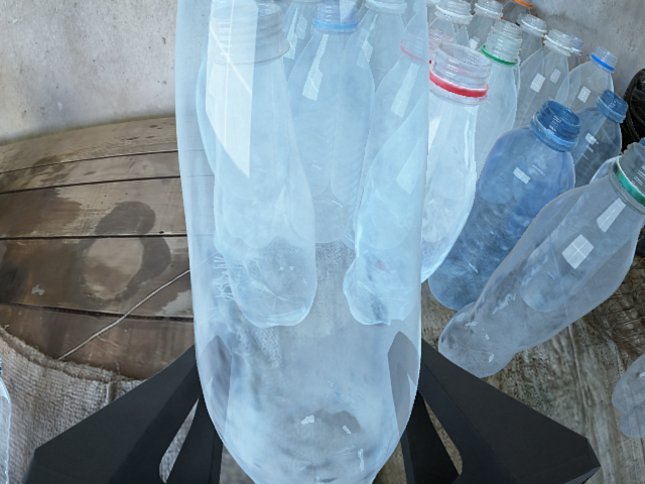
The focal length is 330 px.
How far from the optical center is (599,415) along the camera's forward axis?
0.736 ft

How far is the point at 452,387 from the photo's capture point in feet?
0.210

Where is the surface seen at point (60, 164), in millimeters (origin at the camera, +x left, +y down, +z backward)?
(407, -120, -400)

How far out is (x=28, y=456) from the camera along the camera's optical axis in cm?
17.4

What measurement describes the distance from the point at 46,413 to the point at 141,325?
135 mm

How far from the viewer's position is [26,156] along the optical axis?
415mm

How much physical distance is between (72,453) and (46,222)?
1.441 feet

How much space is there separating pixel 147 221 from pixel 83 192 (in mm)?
134

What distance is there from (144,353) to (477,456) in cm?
28.5

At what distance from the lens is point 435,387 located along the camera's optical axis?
6.9 cm

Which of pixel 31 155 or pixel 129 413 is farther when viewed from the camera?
pixel 31 155

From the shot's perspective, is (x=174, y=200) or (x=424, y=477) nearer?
(x=424, y=477)

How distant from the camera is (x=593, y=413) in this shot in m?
0.227

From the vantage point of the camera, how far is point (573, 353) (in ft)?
0.877

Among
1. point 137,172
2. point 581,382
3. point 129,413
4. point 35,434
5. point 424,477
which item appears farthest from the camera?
point 137,172

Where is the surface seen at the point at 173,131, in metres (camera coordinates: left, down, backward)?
(0.220, -0.163, -0.443)

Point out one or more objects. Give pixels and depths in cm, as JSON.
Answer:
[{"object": "clear bottle", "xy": [510, 311], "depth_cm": 16.7}]

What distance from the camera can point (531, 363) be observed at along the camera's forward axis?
0.263m
